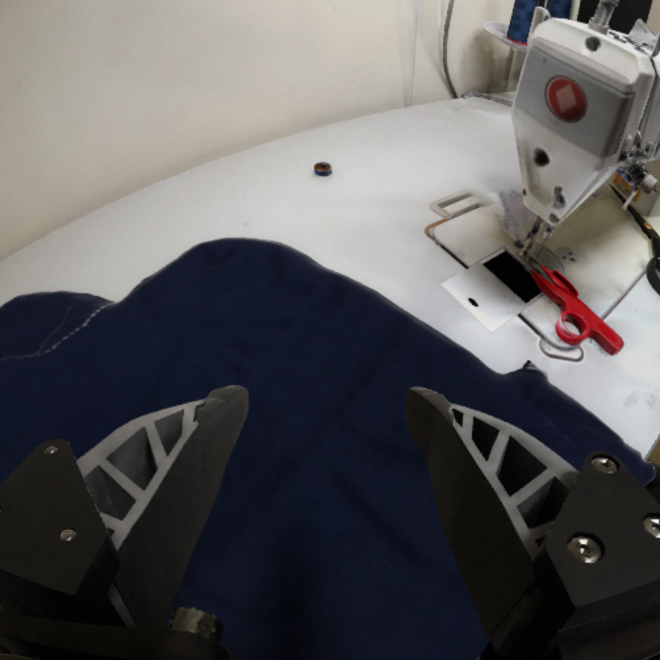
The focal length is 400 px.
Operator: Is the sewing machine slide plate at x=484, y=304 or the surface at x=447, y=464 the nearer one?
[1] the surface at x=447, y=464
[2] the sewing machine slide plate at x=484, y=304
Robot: [1]
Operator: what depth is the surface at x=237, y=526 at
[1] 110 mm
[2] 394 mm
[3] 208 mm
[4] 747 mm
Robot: [3]
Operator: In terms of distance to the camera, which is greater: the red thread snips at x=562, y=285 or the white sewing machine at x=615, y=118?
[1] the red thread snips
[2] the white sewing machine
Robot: [1]
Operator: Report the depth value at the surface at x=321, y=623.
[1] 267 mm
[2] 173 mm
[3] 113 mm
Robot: [2]
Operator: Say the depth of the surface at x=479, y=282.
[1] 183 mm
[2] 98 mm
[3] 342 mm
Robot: [3]
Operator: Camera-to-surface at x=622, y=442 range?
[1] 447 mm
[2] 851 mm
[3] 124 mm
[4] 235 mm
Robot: [4]
